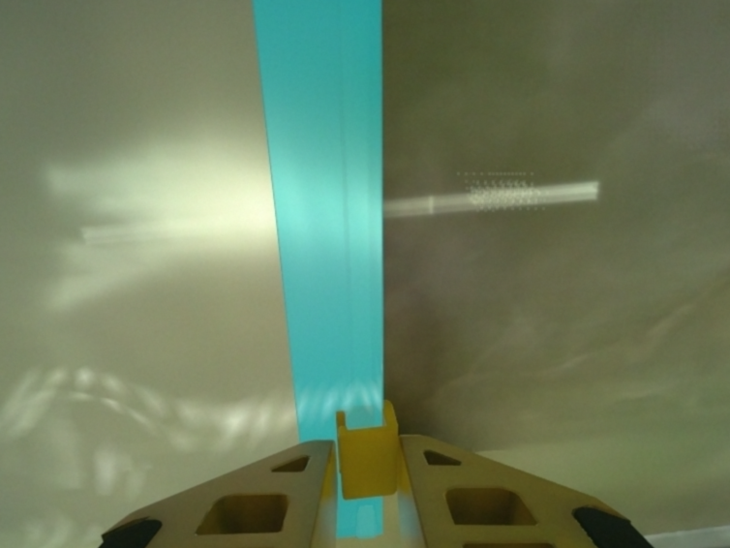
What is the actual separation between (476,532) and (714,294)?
0.201ft

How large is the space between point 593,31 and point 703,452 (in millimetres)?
91

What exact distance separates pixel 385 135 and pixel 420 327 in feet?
0.108

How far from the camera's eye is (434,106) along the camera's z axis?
0.071 meters

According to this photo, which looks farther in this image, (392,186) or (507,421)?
(507,421)

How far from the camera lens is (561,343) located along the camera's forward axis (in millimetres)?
93

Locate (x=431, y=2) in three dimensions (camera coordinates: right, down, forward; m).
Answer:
(0.008, -0.033, 0.065)

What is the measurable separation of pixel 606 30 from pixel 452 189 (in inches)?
1.10

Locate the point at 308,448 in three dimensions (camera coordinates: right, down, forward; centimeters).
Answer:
(-0.9, 2.9, 8.8)

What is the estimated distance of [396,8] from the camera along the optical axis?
6.5 cm

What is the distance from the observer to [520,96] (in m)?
0.071

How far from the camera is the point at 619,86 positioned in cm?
7.2

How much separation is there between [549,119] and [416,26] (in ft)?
0.074

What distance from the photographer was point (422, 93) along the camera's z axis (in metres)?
0.070

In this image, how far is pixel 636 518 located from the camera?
12.0 centimetres

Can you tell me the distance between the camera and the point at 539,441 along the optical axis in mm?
104

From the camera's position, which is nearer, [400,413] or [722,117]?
[722,117]

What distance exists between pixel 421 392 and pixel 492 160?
4.3cm

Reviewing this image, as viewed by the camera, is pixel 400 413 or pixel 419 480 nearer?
pixel 419 480

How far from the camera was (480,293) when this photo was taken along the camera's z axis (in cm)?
8.6

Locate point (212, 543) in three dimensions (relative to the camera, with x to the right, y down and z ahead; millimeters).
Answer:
(-18, 31, 61)
